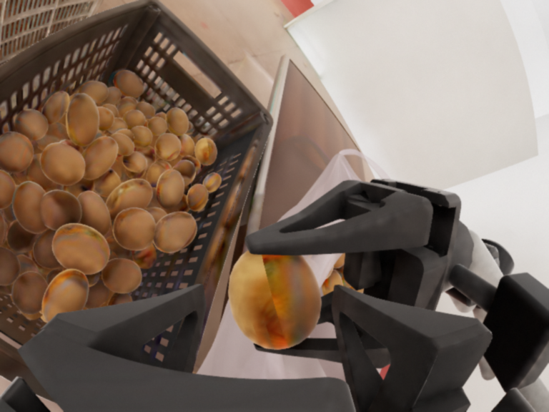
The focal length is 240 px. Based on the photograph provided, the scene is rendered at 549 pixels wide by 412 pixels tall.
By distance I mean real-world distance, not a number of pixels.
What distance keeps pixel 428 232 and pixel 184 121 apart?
1.392ft

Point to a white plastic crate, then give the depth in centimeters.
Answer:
(92, 6), 34.7 centimeters

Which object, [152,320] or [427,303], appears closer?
[152,320]

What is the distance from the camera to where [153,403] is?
2.7cm

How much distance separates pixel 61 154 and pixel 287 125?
0.458m

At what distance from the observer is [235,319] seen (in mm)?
96

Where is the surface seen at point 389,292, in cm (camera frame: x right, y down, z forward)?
(6.4, 4.8, 11.8)

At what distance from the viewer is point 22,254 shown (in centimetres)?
17.9

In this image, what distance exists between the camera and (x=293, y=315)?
0.085 meters

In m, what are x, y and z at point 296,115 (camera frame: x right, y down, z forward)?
(0.056, -0.234, 0.598)

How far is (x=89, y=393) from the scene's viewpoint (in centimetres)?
2.5

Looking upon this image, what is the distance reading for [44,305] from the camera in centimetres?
14.7

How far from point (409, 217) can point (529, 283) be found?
6.9 cm

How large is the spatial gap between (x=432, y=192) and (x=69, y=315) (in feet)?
0.488

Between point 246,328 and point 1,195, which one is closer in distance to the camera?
point 246,328

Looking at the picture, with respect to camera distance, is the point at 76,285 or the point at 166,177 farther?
the point at 166,177

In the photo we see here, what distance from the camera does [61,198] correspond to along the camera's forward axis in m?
0.182

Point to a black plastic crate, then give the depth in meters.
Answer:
(144, 17), 0.284 meters

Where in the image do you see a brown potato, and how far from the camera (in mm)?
[71, 242], 173 mm

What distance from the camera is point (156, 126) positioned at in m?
0.376
